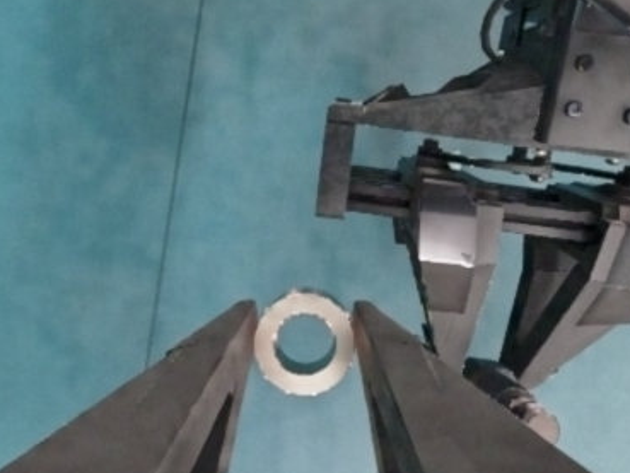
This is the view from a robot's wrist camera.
<question>Is it the case that the point at x=591, y=415 lies farther from the camera than the thick silvery-white ring near x=321, y=371?</question>
<answer>yes</answer>
<question>Find the depth of the point at x=149, y=207. Give it in inches.</question>
<answer>~10.4 in</answer>
<question>Is the gap between the camera and the point at x=374, y=308 smaller than 10 in?</question>
<answer>yes</answer>
